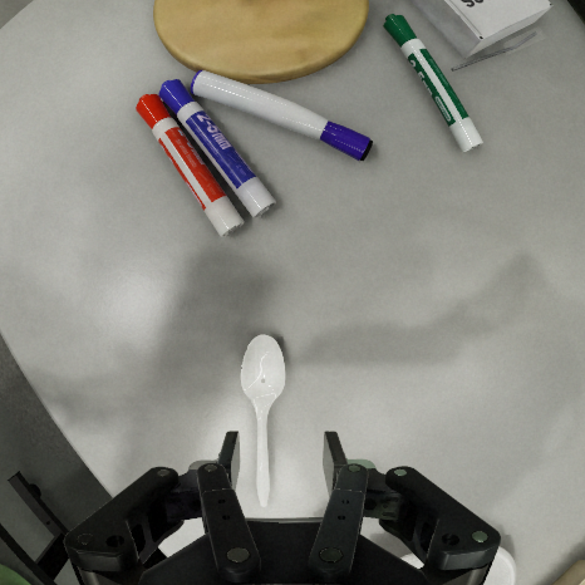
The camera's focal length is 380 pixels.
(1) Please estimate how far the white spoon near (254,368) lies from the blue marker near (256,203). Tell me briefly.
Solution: Best guess: 4.3 inches.
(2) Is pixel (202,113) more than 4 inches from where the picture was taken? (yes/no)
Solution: Yes.
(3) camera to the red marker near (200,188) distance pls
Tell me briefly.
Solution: Maybe 9.0 inches.
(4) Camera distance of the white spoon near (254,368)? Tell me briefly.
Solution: Around 9.9 inches.
